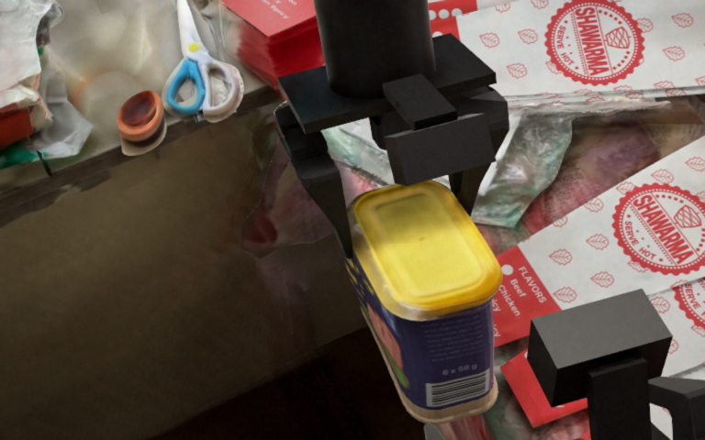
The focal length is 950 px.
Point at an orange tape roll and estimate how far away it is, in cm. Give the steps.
Location: (146, 119)
Endpoints: (137, 93), (146, 153)
Size in pixels = √((146 - 137)² + (153 - 93)²) = 61 px
Physical size ≈ 4.7 cm
Depth = focal length × physical size / size in pixels = 950 × 4.7 / 61 = 73.2 cm
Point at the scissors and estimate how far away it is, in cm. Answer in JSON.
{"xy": [204, 67], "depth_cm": 79.0}
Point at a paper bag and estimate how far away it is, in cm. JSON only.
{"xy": [696, 90], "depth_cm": 72.6}
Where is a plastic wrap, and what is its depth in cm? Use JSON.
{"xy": [538, 133], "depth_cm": 73.6}
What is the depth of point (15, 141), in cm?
73.1
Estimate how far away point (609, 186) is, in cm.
72.6
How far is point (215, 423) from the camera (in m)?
1.387
